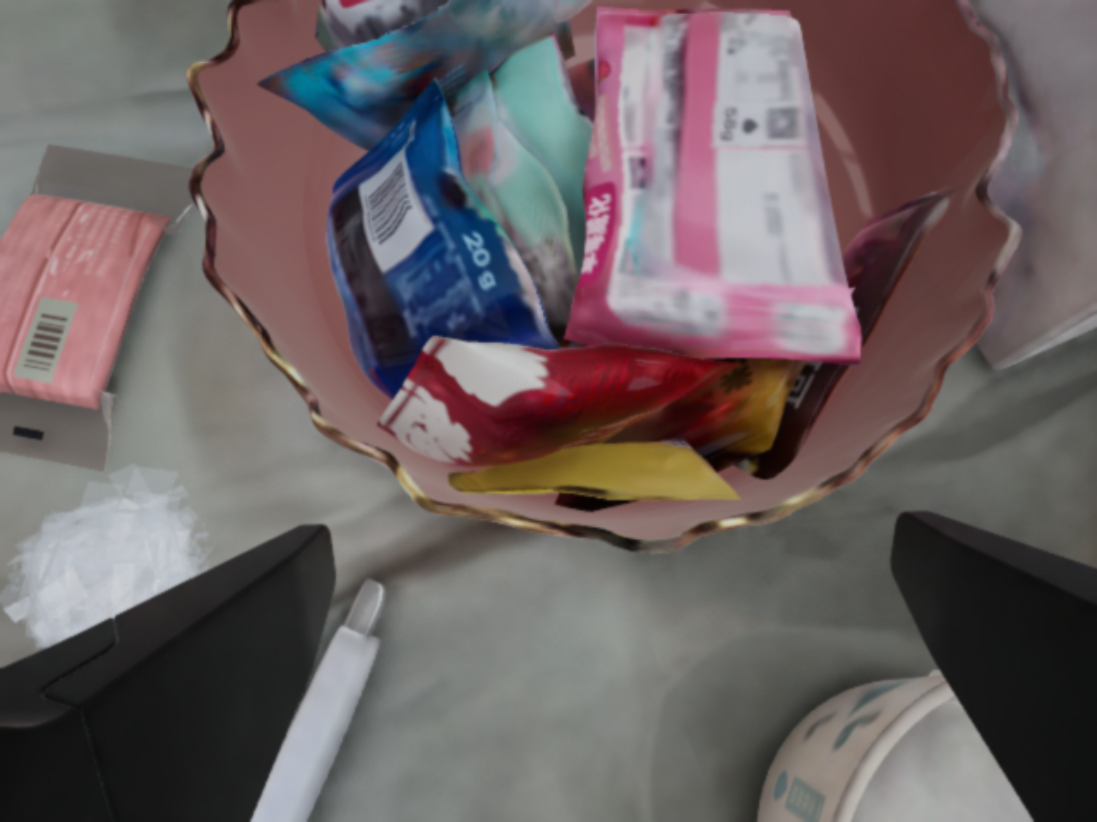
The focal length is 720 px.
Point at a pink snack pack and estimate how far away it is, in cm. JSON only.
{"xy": [665, 225], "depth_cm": 19.1}
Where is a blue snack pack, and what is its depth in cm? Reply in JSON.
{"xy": [413, 283], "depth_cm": 21.0}
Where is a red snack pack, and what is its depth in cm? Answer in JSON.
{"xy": [569, 394], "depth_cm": 17.3}
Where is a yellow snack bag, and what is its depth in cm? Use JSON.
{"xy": [624, 478], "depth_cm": 18.8}
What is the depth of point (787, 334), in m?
0.188
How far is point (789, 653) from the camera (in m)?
0.227
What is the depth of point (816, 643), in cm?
22.8
